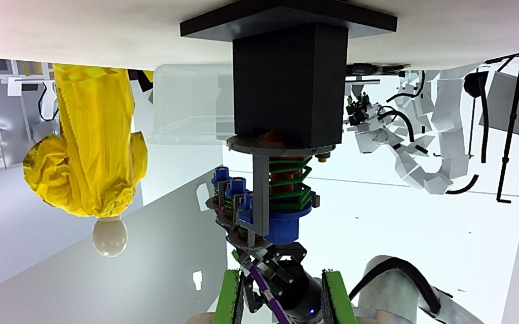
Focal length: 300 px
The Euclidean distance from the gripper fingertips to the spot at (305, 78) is 10.3 centimeters.
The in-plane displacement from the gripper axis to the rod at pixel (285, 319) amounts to 1.1 centimeters to the right and 14.3 centimeters down.
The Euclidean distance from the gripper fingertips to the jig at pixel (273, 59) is 11.7 centimeters.
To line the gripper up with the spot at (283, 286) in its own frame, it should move 1.7 centimeters to the right and 22.1 centimeters down.
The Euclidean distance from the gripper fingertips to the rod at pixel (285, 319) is 19.6 centimeters.
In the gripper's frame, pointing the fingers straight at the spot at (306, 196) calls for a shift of 1.7 centimeters to the right and 2.9 centimeters up.
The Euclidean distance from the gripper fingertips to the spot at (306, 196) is 5.9 centimeters.
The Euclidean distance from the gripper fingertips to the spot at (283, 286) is 36.2 centimeters.
